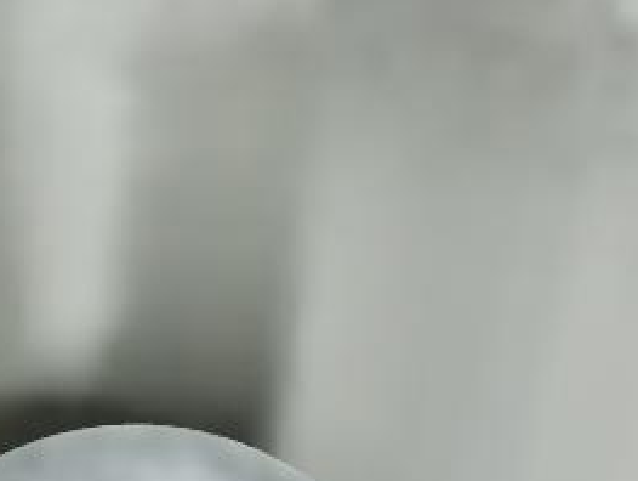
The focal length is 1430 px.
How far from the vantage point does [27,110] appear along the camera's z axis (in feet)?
0.553

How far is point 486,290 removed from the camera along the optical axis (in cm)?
18.0

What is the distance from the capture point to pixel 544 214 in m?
0.177

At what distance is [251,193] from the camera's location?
0.176 meters

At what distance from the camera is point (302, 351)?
7.20 inches

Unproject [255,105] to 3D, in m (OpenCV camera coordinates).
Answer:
(-0.008, -0.016, 0.174)

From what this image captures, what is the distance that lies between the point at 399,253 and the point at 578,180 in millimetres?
23

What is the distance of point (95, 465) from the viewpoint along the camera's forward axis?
138 millimetres

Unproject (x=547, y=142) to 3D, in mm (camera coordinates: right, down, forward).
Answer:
(27, -12, 175)

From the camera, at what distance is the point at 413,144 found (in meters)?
0.178

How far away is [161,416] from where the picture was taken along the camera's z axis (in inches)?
7.09

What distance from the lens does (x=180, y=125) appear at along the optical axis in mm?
171

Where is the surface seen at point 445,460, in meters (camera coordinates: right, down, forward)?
(0.016, 0.028, 0.185)
